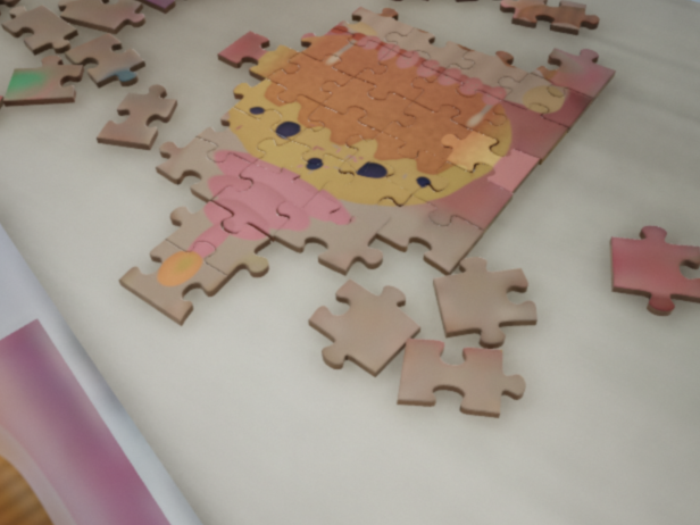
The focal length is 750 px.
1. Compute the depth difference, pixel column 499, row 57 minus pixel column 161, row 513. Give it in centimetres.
roughly 8.6 cm
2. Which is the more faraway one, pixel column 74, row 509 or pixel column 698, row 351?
pixel column 698, row 351
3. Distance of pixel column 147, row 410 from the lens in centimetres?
roughly 15.4 cm
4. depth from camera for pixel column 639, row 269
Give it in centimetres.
roughly 17.2 cm
